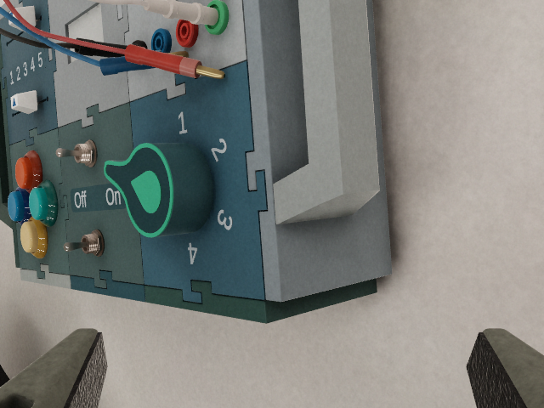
Depth estimate for the red plug at column 179, row 61, please. [mm]
243 mm.
What's the range from the camera to the red wire at column 109, row 48? [mm]
252 mm.
quick check: the white plug at column 179, row 11 or the black wire at column 20, row 38 closer to cam?
The white plug.
Let me check the distance from the red wire at column 109, row 48 to the point at column 329, row 65. [mm]
108 mm.
What depth would a depth sensor at the camera report for the blue wire at column 70, row 53? [mm]
260 mm.
What's the depth of the point at column 149, row 162 in this frame? [mm]
253 mm.
Estimate the distance from the camera to the point at column 437, row 260. [mm]
265 mm.
Please identify which of the point at column 249, row 256 and the point at column 329, row 65 is nearest the camera.
The point at column 329, row 65.
